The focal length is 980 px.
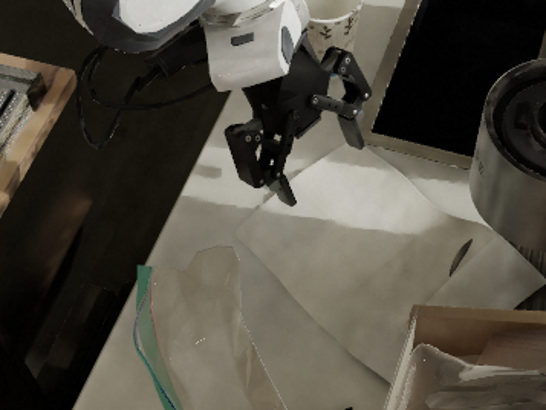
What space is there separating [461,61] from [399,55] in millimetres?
197

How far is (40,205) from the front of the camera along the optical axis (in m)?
2.115

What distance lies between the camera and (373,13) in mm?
1182

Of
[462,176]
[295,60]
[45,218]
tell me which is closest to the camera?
[295,60]

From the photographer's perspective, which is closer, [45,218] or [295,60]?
[295,60]

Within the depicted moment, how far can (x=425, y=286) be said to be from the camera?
0.945 meters

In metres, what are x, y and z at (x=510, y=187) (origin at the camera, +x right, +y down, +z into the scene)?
(0.172, -0.013, 0.716)

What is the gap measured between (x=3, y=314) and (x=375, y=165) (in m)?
1.160

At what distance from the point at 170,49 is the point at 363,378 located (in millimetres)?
354

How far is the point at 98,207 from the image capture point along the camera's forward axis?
2.103 metres

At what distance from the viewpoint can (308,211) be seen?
1026 mm

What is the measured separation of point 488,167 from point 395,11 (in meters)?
0.497

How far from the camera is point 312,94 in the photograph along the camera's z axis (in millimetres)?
887

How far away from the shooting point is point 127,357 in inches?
37.54

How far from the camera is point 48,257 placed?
2042 mm

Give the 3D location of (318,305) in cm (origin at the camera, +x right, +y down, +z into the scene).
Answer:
(4.5, 9.8, 97.0)
